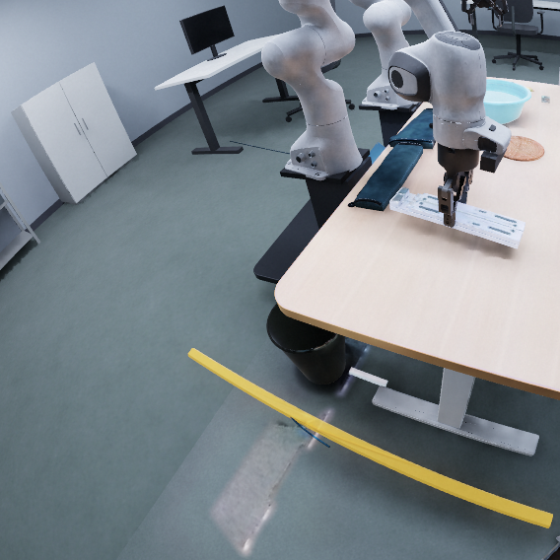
1. If I'm looking through this camera, how far away is the folded laptop stand at (511,238) in mm?
about 562 mm
2. If you measured straight from the spot at (355,193) to the folded laptop stand at (511,238) with a ruler, what would you get in mm?
about 404 mm
3. Need the farther of the spot at (278,253) and the spot at (355,193) from the camera.
the spot at (278,253)
4. What's the 3D distance the brown woven round coaster at (522,154) to the spot at (469,148) in mm?
about 464 mm
